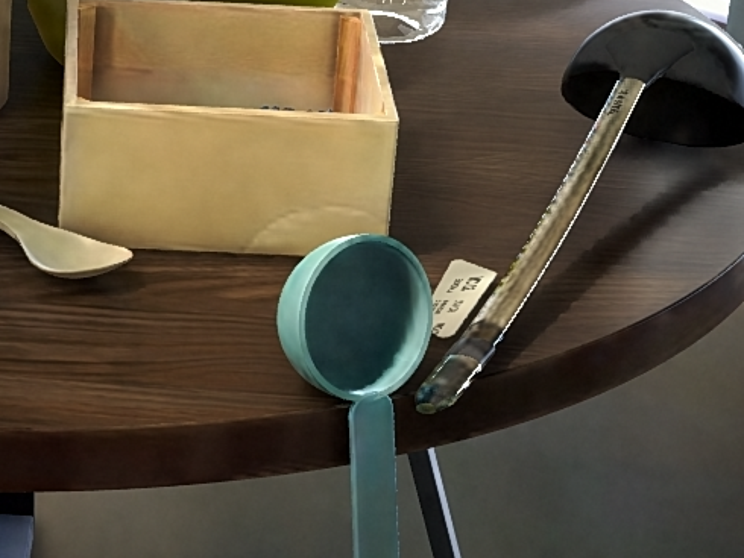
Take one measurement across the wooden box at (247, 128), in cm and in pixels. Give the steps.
True size: about 13.3 cm
Edges: (62, 120), (397, 135)
Size in the image = sqrt((397 - 62)^2 + (135 - 120)^2) = 335 px
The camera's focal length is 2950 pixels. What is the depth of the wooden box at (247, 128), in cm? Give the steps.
Depth = focal length * true size / size in the image = 2950 * 13.3 / 335 = 117.1 cm
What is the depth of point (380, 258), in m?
1.083
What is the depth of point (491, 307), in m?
1.123
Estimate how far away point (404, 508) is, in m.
2.139
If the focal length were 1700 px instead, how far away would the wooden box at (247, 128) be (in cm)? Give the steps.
Depth = focal length * true size / size in the image = 1700 * 13.3 / 335 = 67.5 cm
